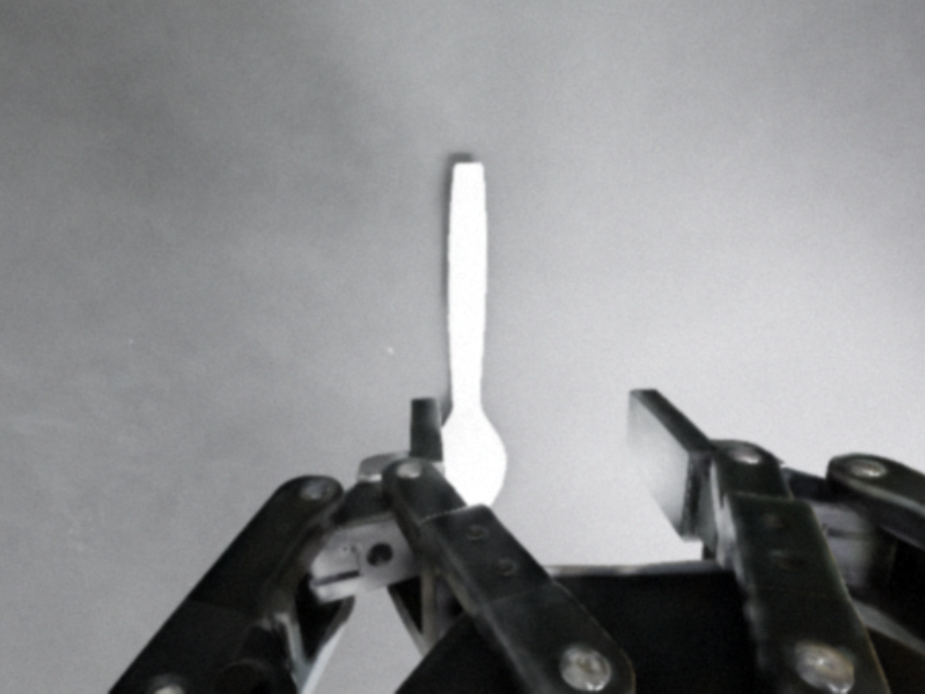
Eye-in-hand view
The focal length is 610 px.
| the white spoon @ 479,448 lateral offset from jaws (cm; count right as positive) | -0.6 |
| pixel 365,105 separation from fingertips (cm) | 11.2 |
| end effector advance needed to reach the white spoon (cm) | 5.5 |
| end-effector offset to pixel 613,88 (cm; positive means right and down and forward) | (3.2, -8.9, 5.8) |
| remaining fingertip advance to pixel 518,184 (cm) | 6.0 |
| Image up/down needed from the gripper's centerline for the white spoon | down |
| wrist-cam vertical offset from the tool axis to pixel 518,184 (cm; count down as positive) | -6.0 |
